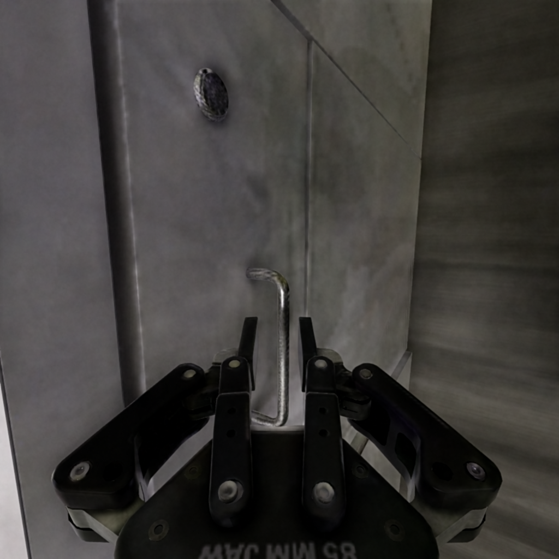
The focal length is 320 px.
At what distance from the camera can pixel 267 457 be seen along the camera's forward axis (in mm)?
101

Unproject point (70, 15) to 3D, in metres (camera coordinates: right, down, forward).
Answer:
(-0.072, -0.091, 0.109)

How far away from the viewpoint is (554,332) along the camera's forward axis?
70.3 centimetres

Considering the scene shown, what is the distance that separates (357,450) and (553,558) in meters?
0.834

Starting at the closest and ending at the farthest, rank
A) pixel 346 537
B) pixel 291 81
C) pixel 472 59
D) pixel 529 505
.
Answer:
pixel 346 537, pixel 291 81, pixel 472 59, pixel 529 505

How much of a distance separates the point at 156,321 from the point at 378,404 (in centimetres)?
10.8

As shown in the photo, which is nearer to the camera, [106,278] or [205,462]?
[205,462]

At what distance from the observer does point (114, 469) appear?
9.8 cm

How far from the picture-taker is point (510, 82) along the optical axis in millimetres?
682

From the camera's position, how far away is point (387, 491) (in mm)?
92

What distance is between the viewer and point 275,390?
25.0cm

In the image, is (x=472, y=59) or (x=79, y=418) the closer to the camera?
(x=79, y=418)

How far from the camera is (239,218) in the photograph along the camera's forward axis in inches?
7.65

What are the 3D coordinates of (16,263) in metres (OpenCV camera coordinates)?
(-0.085, -0.005, 0.102)

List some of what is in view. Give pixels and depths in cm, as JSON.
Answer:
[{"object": "cabinet door", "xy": [352, 293], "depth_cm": 38.6}]

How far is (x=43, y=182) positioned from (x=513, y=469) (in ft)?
3.494

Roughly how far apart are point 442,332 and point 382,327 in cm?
38.4

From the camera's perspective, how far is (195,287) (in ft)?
0.553
